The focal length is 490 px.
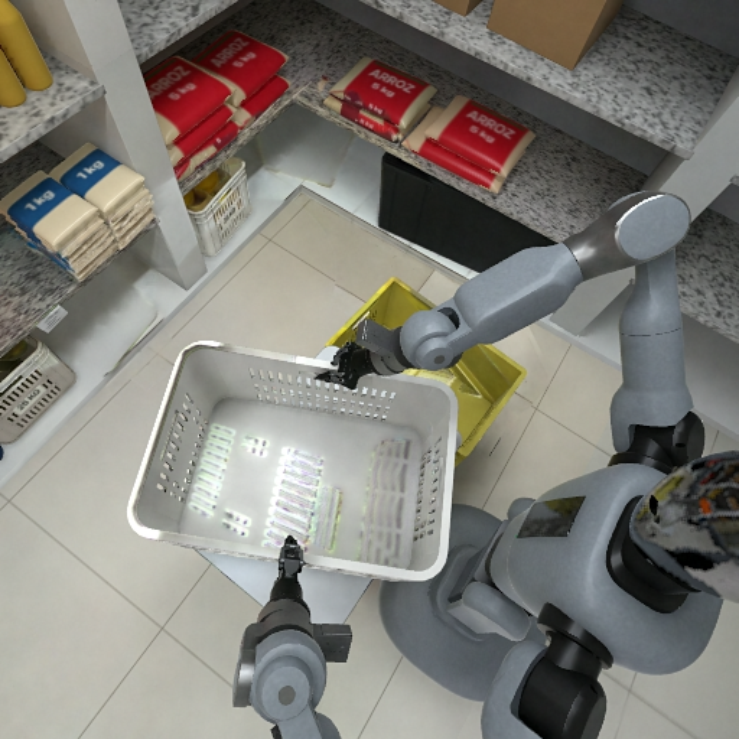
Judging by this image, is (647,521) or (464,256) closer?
(647,521)

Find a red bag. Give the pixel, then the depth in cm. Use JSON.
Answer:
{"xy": [348, 114], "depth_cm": 206.3}

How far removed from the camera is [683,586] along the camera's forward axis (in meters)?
0.577

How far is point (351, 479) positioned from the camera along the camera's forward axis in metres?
1.168

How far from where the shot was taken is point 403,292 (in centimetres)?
171.1

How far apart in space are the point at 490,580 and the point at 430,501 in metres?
0.234

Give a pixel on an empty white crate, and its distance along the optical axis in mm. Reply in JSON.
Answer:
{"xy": [368, 526], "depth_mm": 1130}

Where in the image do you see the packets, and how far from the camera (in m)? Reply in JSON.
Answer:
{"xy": [110, 195], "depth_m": 1.565}

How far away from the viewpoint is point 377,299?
167.5cm

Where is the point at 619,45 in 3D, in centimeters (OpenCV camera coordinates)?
(84.4, -109.2, 165.4)

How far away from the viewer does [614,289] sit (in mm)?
2011

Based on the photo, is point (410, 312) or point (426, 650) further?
point (410, 312)

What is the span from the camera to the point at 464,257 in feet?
7.868

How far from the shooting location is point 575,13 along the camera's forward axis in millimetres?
1446

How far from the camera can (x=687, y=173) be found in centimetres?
152.2

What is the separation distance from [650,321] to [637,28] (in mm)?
1567

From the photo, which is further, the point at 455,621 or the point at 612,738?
the point at 612,738

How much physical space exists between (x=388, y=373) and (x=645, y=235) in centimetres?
43.3

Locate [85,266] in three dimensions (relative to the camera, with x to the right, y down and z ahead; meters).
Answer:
(-0.944, -0.344, 1.634)

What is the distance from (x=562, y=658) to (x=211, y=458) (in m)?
0.828
